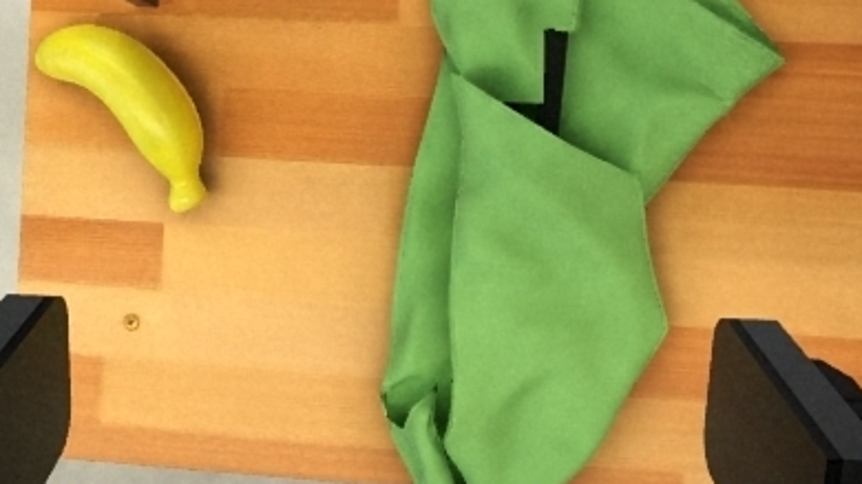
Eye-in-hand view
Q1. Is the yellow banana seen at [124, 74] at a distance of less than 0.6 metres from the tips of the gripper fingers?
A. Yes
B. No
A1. A

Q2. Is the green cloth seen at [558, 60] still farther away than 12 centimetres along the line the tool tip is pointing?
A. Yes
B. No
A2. A

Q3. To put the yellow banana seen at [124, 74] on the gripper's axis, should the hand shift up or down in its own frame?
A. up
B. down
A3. B

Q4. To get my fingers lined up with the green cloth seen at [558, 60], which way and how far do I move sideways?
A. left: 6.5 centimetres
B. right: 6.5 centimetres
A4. B

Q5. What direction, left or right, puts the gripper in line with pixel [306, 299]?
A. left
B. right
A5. A

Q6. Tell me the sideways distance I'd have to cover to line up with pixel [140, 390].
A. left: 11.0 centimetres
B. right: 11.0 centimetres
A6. A

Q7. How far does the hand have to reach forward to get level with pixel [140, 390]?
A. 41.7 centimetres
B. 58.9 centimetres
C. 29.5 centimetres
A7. C

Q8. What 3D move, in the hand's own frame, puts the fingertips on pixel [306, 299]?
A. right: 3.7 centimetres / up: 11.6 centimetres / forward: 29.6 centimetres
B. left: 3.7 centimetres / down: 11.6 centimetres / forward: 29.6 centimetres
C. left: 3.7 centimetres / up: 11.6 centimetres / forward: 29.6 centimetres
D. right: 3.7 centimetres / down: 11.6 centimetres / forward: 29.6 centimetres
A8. B

